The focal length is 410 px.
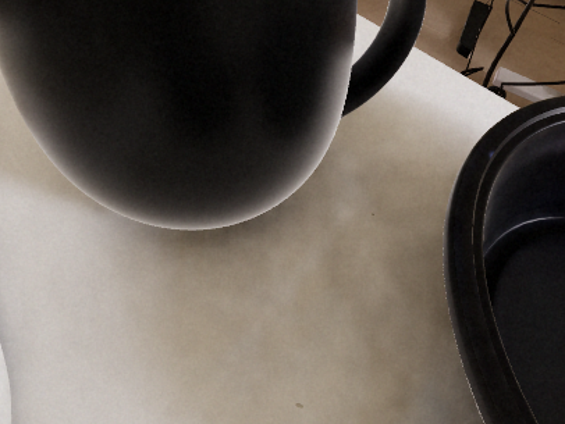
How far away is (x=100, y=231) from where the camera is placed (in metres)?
0.167

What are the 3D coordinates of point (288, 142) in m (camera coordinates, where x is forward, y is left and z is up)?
(0.112, -0.003, 0.020)

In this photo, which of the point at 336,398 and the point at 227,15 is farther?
the point at 336,398

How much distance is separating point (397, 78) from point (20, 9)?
0.191 m

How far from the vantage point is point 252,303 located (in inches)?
6.14

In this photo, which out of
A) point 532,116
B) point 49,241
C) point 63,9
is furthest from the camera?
point 49,241

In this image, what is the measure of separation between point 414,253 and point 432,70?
0.127 metres

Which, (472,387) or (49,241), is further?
(49,241)

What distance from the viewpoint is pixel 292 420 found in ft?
0.453

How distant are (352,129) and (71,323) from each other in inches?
5.56

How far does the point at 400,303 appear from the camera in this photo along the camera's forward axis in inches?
6.26

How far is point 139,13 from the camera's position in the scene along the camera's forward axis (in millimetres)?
76

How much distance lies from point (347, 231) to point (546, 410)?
9.2 cm

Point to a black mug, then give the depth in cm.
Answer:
(240, 128), 9.9 cm

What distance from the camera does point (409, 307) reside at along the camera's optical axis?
158mm

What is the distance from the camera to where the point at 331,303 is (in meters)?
0.158

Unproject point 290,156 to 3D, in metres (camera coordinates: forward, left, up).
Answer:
(0.117, -0.003, 0.017)

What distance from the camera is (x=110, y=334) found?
0.487 feet
